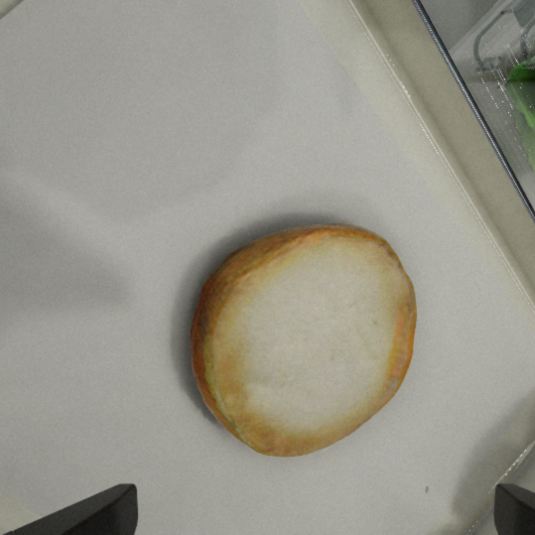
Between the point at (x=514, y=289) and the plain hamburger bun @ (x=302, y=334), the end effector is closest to the plain hamburger bun @ (x=302, y=334).
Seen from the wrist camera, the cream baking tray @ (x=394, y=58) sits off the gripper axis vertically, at 4.5 inches up.
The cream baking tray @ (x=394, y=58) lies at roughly 10.0 inches from the camera.
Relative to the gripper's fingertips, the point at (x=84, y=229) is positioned 3.1 inches to the left, 2.0 inches up and 2.9 inches forward.
